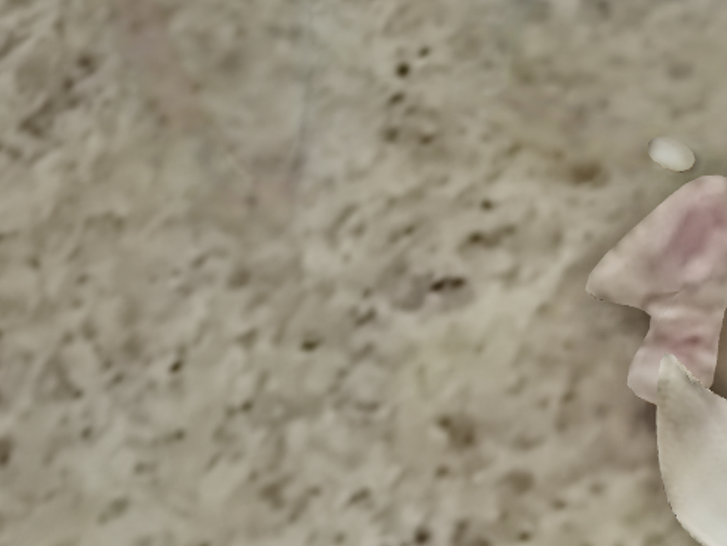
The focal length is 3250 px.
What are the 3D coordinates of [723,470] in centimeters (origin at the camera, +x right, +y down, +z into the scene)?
(4.5, 2.5, 40.9)

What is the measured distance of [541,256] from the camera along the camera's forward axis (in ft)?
1.424

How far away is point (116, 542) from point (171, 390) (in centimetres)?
2.3

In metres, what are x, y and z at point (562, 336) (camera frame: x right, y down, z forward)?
(0.026, 0.008, 0.428)

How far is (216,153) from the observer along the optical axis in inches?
17.90

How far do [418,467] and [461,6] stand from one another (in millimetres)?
71

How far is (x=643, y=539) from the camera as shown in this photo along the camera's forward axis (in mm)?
411

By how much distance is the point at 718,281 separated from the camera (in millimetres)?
423

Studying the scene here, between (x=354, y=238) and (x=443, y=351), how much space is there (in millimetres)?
22

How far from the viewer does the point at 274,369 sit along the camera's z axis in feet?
1.431

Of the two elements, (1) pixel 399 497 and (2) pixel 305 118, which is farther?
(2) pixel 305 118

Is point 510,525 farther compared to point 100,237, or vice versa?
point 100,237

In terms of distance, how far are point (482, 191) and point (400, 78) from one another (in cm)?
2.3

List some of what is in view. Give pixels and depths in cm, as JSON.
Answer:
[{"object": "pink garlic peel", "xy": [706, 265], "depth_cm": 42.4}]

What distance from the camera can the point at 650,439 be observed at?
0.418 metres

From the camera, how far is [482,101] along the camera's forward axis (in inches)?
17.63

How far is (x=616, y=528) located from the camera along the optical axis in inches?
16.26
